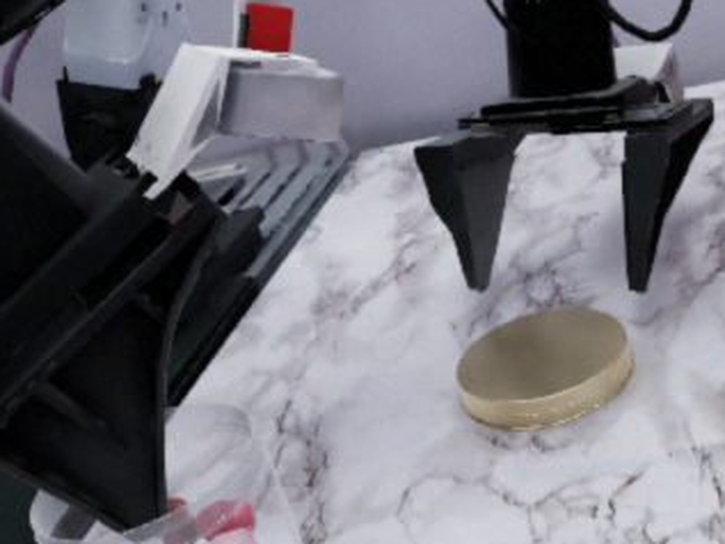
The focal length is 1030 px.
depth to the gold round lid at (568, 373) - 46.3 cm
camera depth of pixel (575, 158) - 76.2 cm
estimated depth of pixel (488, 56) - 91.0 cm
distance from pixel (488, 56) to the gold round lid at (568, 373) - 50.7 cm
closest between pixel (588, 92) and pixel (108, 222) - pixel (108, 222)
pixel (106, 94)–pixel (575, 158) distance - 33.0 cm
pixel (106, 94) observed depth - 64.4 cm
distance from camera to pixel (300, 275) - 70.9 cm
